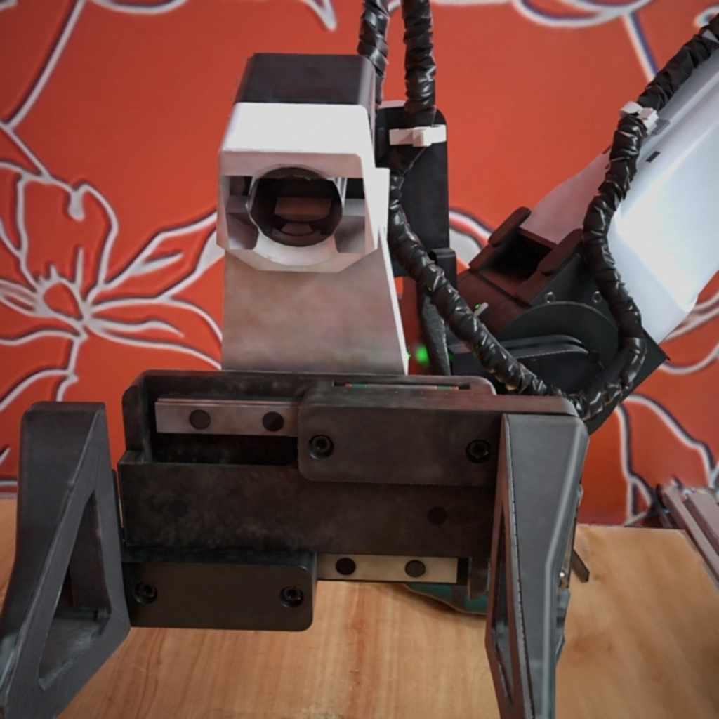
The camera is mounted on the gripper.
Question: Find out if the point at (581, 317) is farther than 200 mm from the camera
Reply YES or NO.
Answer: YES

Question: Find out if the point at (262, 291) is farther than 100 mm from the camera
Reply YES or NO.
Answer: YES

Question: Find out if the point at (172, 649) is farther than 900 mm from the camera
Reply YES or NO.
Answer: NO

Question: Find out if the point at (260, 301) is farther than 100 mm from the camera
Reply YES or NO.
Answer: YES

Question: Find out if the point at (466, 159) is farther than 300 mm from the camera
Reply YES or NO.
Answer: YES

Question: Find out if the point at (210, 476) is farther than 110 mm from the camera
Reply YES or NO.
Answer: YES

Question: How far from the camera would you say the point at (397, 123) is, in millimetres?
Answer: 280 mm

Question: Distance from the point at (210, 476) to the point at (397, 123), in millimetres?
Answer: 133 mm

